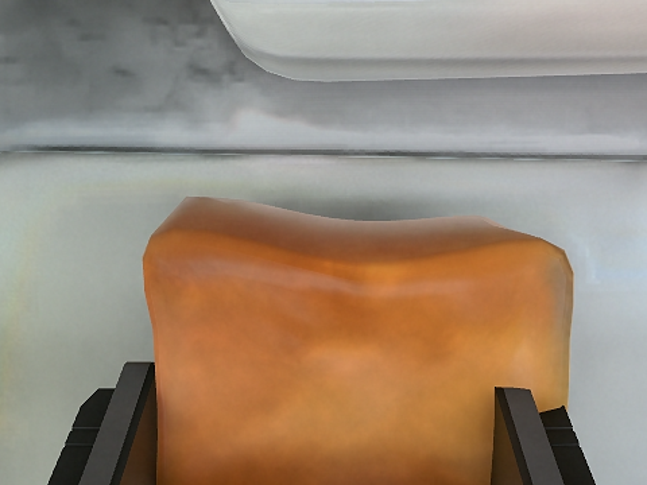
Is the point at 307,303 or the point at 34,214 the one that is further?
the point at 34,214

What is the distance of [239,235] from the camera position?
137 mm

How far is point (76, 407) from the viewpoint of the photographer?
219 mm

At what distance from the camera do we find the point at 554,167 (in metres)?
0.215

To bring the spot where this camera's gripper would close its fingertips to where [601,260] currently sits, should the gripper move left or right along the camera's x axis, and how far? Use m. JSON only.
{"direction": "right", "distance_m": 0.082}

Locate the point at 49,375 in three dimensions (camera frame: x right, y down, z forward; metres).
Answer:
(-0.082, 0.040, 0.219)

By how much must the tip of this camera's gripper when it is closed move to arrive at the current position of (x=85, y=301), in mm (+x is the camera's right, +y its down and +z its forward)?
(-71, -15, 66)

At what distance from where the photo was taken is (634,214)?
21.5 cm

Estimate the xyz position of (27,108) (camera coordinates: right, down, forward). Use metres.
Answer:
(-0.098, -0.045, 0.245)

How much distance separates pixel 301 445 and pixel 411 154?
0.415 feet

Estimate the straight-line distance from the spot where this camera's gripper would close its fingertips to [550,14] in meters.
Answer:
0.112

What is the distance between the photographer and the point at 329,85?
243mm

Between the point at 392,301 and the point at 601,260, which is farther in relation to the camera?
the point at 601,260

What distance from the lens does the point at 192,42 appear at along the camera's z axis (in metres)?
0.244

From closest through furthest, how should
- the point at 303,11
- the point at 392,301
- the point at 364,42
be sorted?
the point at 392,301 < the point at 303,11 < the point at 364,42

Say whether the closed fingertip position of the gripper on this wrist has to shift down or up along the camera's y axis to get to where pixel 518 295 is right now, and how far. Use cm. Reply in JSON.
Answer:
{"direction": "up", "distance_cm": 2.2}

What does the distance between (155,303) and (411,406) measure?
0.171ft

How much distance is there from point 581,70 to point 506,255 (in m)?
0.118

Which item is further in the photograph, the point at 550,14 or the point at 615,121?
the point at 615,121

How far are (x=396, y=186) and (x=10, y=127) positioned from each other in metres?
0.131

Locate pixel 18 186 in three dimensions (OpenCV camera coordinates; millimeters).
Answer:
(-90, -17, 218)

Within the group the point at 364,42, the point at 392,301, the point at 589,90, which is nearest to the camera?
the point at 392,301

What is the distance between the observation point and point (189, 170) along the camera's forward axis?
217 mm

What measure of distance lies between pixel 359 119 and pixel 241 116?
0.039 m

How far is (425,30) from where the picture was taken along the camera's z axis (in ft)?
0.636

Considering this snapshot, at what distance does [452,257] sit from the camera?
0.443 ft

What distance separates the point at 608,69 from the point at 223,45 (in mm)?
124
